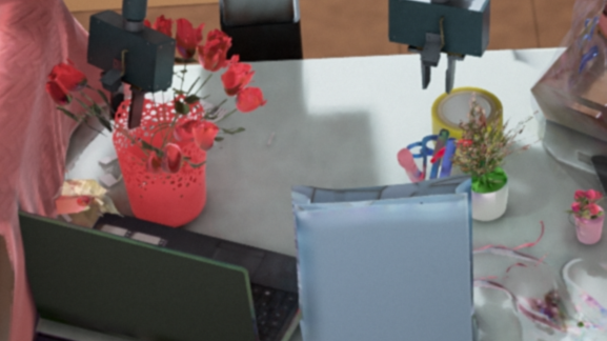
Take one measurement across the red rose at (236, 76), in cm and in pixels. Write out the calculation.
True span ≈ 5.6 cm
Edge pixels: (225, 92), (246, 64)
Span in the image = sqrt((246 - 225)^2 + (92 - 64)^2) = 35 px
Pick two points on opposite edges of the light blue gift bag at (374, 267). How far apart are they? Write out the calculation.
True span ≈ 25.9 cm
Edge pixels: (297, 272), (473, 261)
Span in the image = sqrt((473 - 297)^2 + (272 - 261)^2) = 176 px
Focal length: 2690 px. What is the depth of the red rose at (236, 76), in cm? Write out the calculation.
Distance = focal length * true span / span in the image = 2690 * 5.6 / 35 = 430.4 cm
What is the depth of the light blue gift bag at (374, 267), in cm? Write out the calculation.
Distance = focal length * true span / span in the image = 2690 * 25.9 / 176 = 395.9 cm
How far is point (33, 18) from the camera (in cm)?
428.0
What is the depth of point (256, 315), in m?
4.139
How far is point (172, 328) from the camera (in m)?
4.056
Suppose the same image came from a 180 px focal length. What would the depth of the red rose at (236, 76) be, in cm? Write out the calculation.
Distance = focal length * true span / span in the image = 180 * 5.6 / 35 = 28.8 cm
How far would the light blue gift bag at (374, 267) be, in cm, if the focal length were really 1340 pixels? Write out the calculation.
Distance = focal length * true span / span in the image = 1340 * 25.9 / 176 = 197.2 cm
